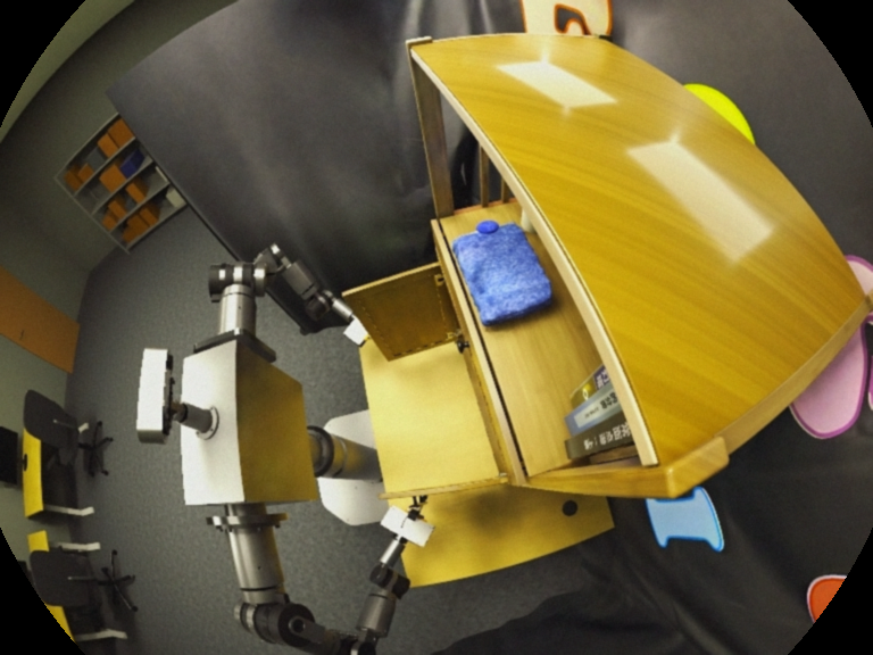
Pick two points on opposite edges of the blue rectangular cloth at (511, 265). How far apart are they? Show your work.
True span ≈ 13.5 cm
Opposite edges: (466, 284), (536, 255)
Span in the image = √((536 − 466)² + (284 − 255)²) = 76 px
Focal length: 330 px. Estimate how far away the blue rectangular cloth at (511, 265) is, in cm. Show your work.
Distance from the camera = focal length × true span / span in the image = 330 × 13.5 / 76 = 58.6 cm
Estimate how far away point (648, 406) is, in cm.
12.4
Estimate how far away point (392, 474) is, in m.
1.146
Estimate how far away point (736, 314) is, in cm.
13.5
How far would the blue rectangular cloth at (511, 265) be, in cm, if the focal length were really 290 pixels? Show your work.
Distance from the camera = focal length × true span / span in the image = 290 × 13.5 / 76 = 51.5 cm
